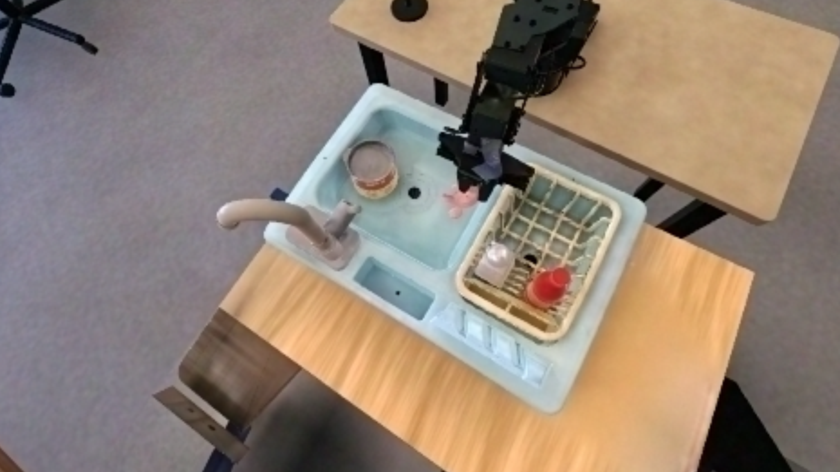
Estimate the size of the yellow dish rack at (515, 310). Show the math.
True size: about 18.6 cm
Edge pixels: (502, 320), (576, 184)
Apparent size = sqrt((576 - 502)^2 + (320 - 184)^2) = 155 px
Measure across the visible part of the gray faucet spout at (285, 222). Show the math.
True size: about 10.9 cm
Edge pixels: (221, 207), (328, 232)
Apparent size = sqrt((328 - 221)^2 + (232 - 207)^2) = 110 px
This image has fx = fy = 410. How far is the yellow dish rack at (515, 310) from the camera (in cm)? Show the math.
Depth = focal length * true size / apparent size = 410 * 18.6 / 155 = 49.2 cm
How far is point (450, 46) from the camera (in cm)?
75.4
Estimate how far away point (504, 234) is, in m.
0.539
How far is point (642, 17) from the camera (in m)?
0.737
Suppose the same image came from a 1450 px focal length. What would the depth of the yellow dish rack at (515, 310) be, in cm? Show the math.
Depth = focal length * true size / apparent size = 1450 * 18.6 / 155 = 174.0 cm
